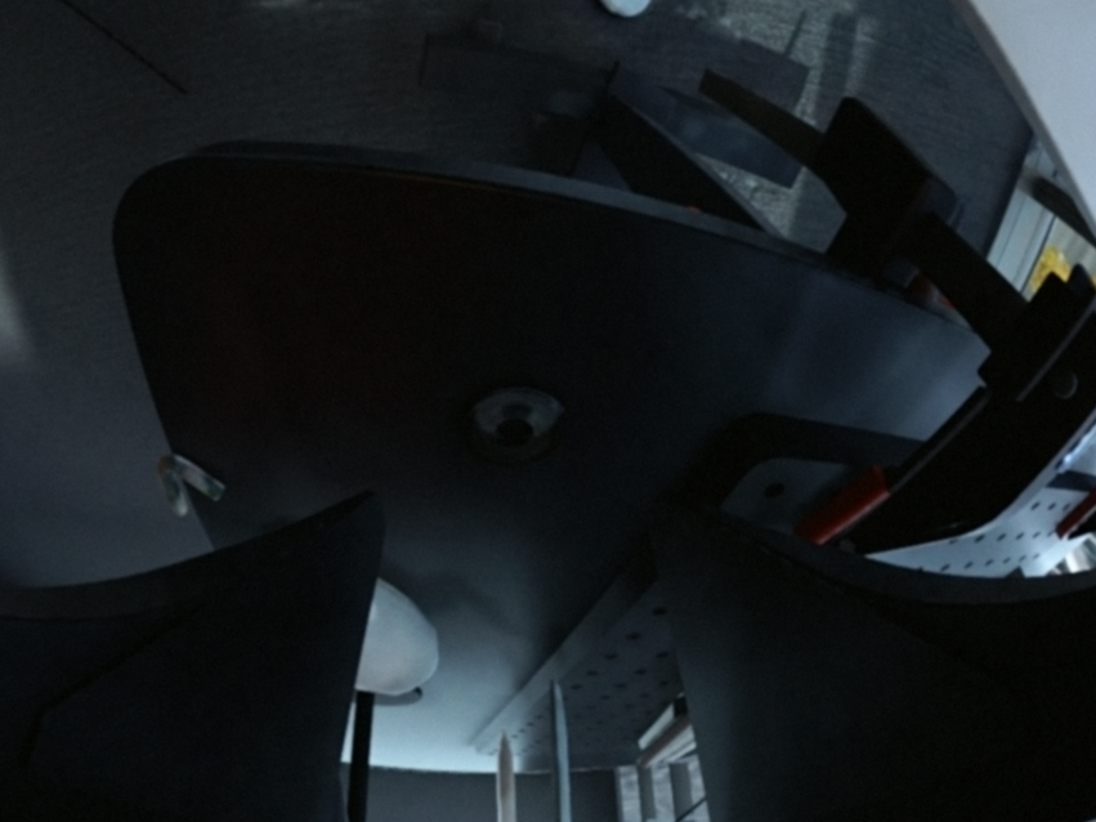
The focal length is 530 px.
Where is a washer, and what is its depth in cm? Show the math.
Pixel: (515, 451)
Edge pixels: (461, 427), (567, 427)
Span in the image = 567 − 461 = 106 px
Actual span ≈ 2.5 cm
Distance = focal length × actual span / span in the image = 530 × 2.5 / 106 = 12.5 cm
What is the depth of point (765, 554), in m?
0.06
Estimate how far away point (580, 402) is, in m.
0.12
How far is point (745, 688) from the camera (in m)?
0.06
